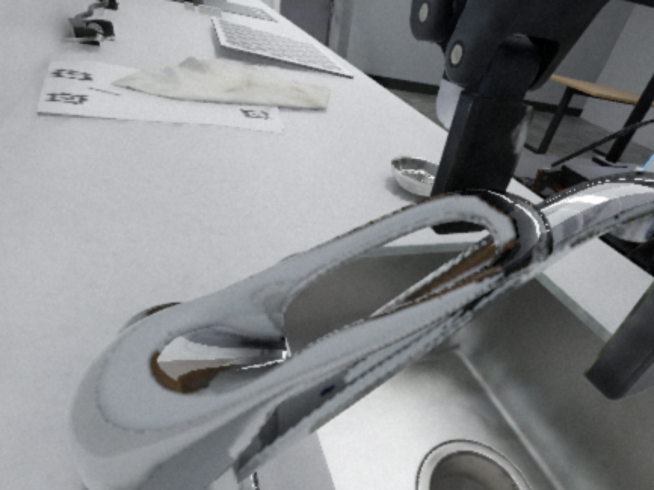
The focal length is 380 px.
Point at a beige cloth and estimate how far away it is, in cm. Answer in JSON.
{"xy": [182, 79], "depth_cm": 57.3}
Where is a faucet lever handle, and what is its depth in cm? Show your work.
Pixel: (139, 398)
Opposite edges: (77, 467), (496, 189)
Span in pixels = sqrt((496 - 77)^2 + (467 - 189)^2) = 503 px
True span ≈ 11.8 cm
Distance = focal length * true span / span in pixels = 380 * 11.8 / 503 = 8.9 cm
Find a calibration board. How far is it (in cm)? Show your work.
Pixel: (302, 55)
Opposite edges: (216, 32), (338, 62)
Span in pixels = sqrt((338 - 216)^2 + (62 - 32)^2) = 126 px
True span ≈ 29.5 cm
Distance = focal length * true span / span in pixels = 380 * 29.5 / 126 = 89.0 cm
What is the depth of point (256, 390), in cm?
8.3
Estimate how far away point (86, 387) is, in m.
0.091
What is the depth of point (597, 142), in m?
0.602
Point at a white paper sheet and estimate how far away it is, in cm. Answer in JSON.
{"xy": [92, 91], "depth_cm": 49.8}
